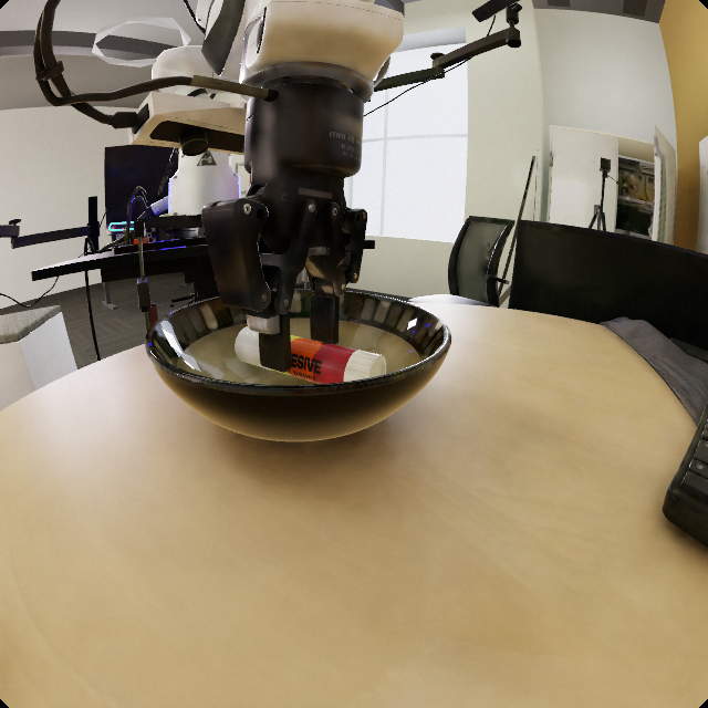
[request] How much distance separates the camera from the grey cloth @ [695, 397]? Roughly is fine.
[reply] about 0.24 metres
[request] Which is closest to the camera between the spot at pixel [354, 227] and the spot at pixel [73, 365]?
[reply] the spot at pixel [354, 227]
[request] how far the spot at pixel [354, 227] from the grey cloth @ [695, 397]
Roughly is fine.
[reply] about 0.40 metres
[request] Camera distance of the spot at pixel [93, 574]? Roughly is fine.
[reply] about 0.09 metres
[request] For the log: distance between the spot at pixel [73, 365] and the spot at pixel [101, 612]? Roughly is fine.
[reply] about 1.83 metres
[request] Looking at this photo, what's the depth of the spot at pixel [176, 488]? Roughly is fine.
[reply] about 0.15 metres
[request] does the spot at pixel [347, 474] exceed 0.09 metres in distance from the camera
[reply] yep
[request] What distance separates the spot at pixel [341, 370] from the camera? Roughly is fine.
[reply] about 0.21 metres
